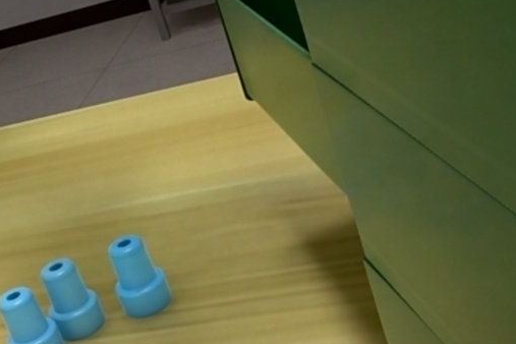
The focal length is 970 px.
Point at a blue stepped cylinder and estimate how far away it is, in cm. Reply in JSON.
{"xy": [21, 318], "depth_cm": 47.2}
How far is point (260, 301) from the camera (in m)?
0.473
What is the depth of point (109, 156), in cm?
69.6
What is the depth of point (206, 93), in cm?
74.2
